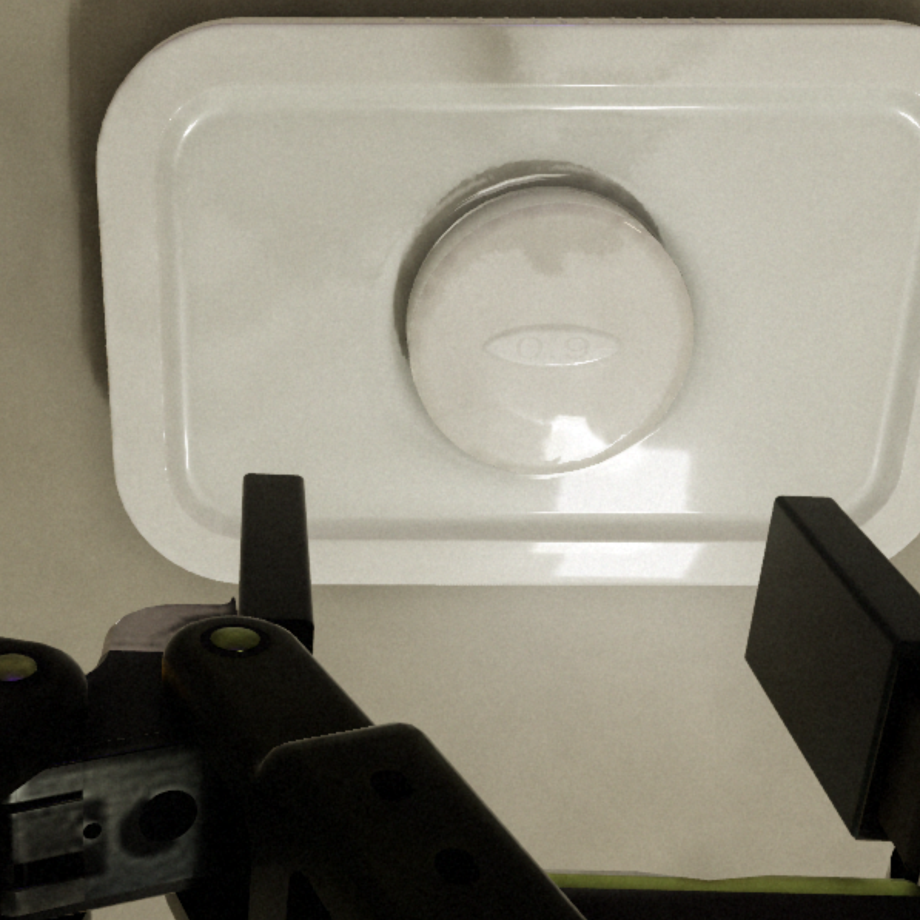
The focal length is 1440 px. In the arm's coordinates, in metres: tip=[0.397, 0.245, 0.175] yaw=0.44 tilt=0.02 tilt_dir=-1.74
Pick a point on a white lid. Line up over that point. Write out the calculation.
White lid: at (689, 262)
Going straight down, the gripper lands at: (464, 329)
Gap right in the picture ≈ 0.040 m
Gap up in the picture ≈ 0.010 m
Picture right, in the arm's axes = (cos(yaw), sin(yaw)) = (cos(0.44), sin(0.44)) = (0.905, 0.426)
Picture up, in the arm's axes = (-sin(yaw), cos(yaw)) = (-0.426, 0.905)
Move = gap right × picture right + gap up × picture up = 0.040 × (0.905, 0.426) + 0.010 × (-0.426, 0.905) = (0.032, 0.026) m
New position = tip + move = (0.397, 0.245) + (0.032, 0.026) = (0.429, 0.271) m
Distance to move = √(0.032² + 0.026²) = 0.041 m
Lined up before moving (within 0.02 m)? 0.041 ≥ 0.02, so no
